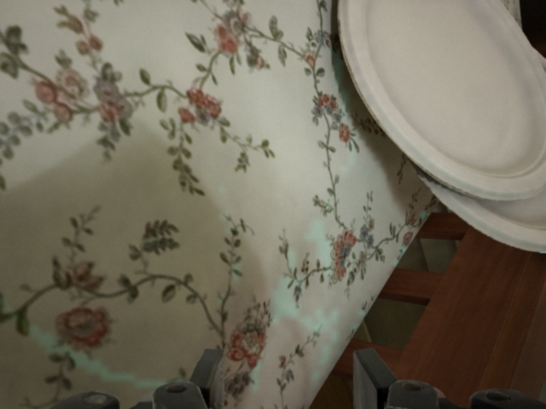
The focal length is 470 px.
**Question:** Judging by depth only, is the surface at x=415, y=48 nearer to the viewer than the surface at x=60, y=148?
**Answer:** Nope.

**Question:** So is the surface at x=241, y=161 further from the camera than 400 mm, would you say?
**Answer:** Nope.

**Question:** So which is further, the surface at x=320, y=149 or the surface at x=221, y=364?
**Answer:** The surface at x=320, y=149.

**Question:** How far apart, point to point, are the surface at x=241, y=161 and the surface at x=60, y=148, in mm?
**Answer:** 110 mm.

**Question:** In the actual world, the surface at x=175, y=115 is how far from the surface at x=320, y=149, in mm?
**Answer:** 122 mm.

